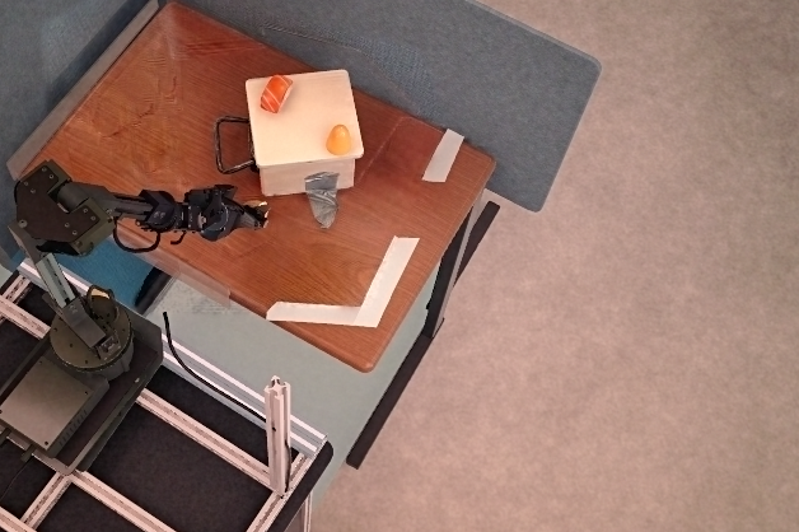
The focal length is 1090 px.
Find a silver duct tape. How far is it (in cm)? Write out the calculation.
Location: (326, 199)
Edges: (323, 172), (323, 228)
Size in pixels = 228 - 172 = 56 px
Physical size ~ 8.1 cm
Depth = focal length * physical size / size in pixels = 1090 * 8.1 / 56 = 157.7 cm
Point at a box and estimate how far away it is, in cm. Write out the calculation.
Location: (284, 149)
Edges: (253, 138), (358, 127)
Size in pixels = sqrt((358 - 253)**2 + (138 - 127)**2) = 106 px
Physical size ~ 14.8 cm
Depth = focal length * physical size / size in pixels = 1090 * 14.8 / 106 = 152.2 cm
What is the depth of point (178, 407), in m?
1.471
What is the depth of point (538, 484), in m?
2.090
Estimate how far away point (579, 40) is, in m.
2.554
